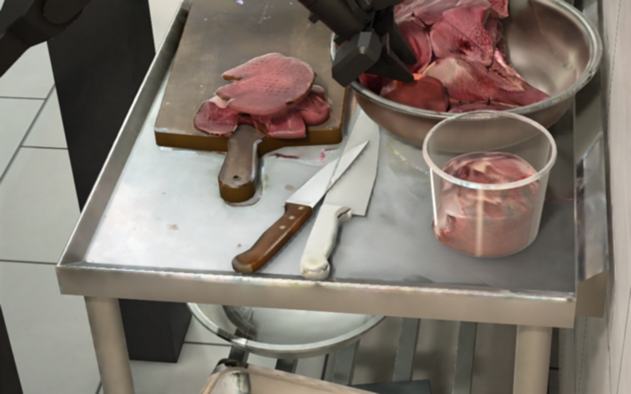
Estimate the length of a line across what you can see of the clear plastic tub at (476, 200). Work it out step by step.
True size: about 17.1 cm
Edge pixels: (464, 254), (499, 110)
Size in the image = sqrt((499 - 464)^2 + (254 - 110)^2) = 148 px
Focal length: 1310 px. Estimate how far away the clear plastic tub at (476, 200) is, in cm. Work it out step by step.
Depth = focal length * true size / size in the image = 1310 * 17.1 / 148 = 151.4 cm
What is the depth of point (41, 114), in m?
3.35
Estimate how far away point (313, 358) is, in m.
2.59
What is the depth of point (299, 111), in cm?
162.3
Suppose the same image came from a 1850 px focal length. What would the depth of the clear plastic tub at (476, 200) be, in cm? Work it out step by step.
Depth = focal length * true size / size in the image = 1850 * 17.1 / 148 = 213.8 cm
